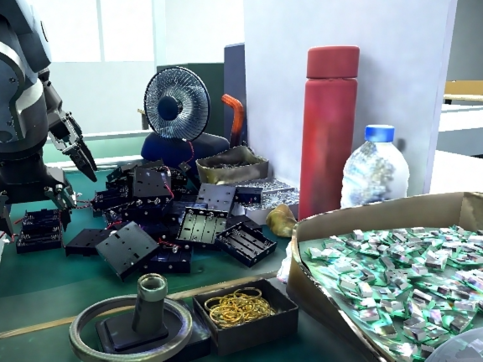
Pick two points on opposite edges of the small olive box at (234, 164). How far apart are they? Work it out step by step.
Physical size ~ 14.6 cm
Opposite edges: (197, 169), (269, 160)
Size in the image = sqrt((269 - 197)**2 + (169 - 160)**2) = 73 px
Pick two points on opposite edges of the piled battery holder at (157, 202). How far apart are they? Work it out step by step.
Physical size ~ 8.7 cm
Opposite edges: (122, 219), (173, 196)
Size in the image = sqrt((173 - 122)**2 + (219 - 196)**2) = 56 px
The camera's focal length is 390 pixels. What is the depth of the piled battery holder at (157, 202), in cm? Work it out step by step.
Distance from the camera = focal length * physical size / size in the image = 390 * 8.7 / 56 = 60.6 cm
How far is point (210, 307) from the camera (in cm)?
38.9
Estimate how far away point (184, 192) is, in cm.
74.7
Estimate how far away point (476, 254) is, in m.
0.363
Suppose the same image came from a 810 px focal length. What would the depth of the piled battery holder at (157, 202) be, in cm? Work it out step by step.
Distance from the camera = focal length * physical size / size in the image = 810 * 8.7 / 56 = 125.8 cm
